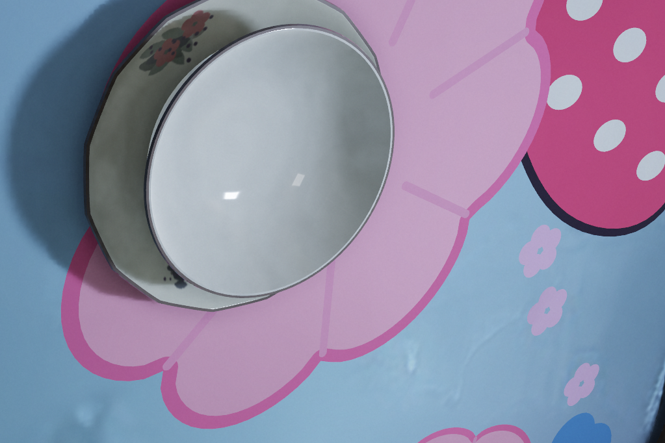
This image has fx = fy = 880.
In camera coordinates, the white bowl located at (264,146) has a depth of 304 mm.
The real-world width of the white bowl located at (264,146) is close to 90 mm.
